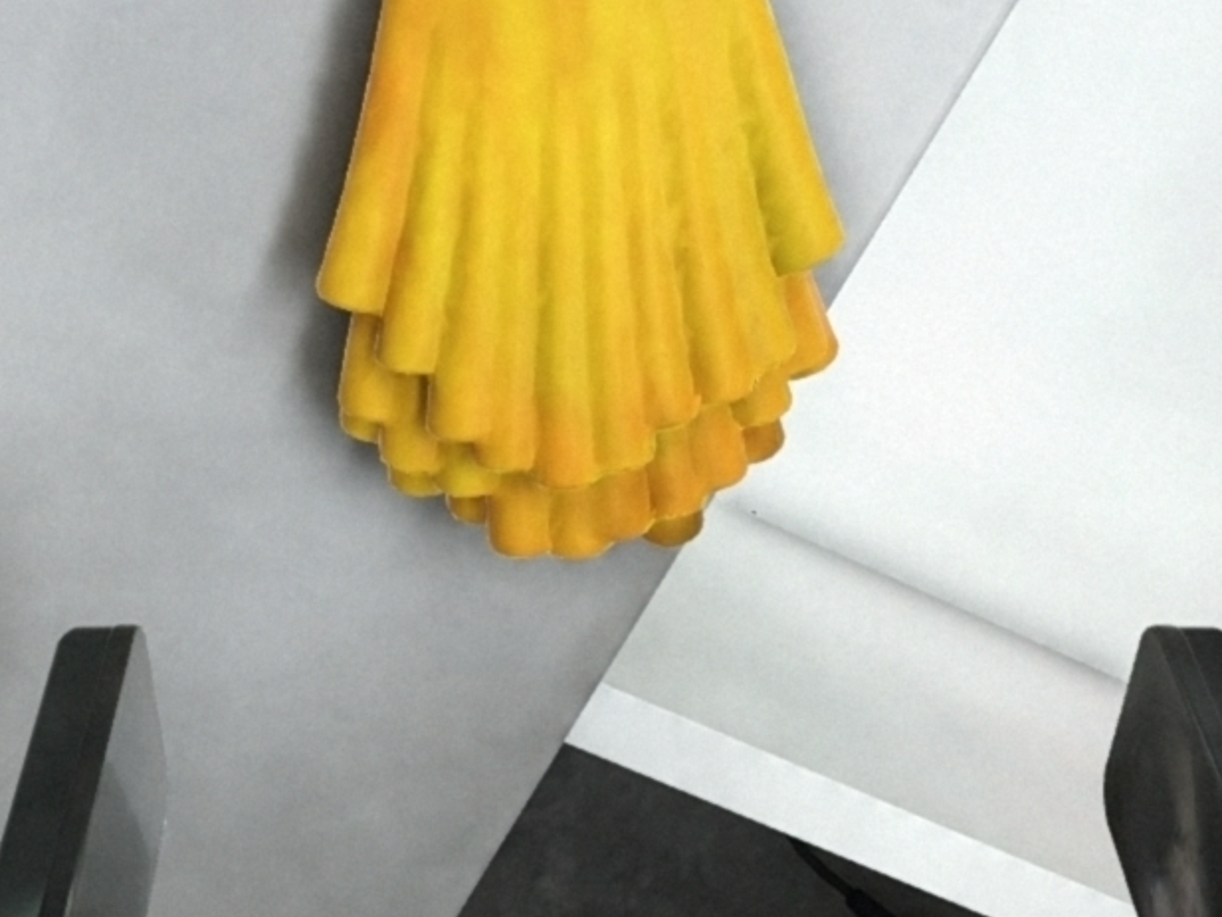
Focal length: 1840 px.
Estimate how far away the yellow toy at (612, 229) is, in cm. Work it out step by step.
Physical size ≈ 4.9 cm
Endpoints: (320, 267), (831, 201)
Apparent size = √((831 - 320)² + (267 - 201)²) = 515 px
Depth = focal length × physical size / apparent size = 1840 × 4.9 / 515 = 17.5 cm
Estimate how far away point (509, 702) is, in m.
0.224
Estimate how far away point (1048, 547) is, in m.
0.397
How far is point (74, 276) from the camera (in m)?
0.200
